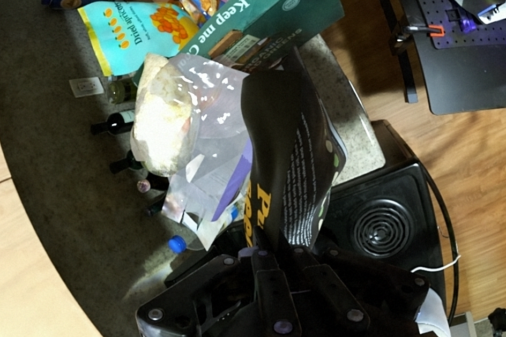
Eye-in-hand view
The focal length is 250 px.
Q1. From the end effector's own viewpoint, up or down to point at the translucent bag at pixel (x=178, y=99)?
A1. Up.

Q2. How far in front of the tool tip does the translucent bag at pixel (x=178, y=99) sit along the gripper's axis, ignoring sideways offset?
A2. 0.223 m.

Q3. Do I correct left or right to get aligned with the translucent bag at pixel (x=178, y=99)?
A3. Left.

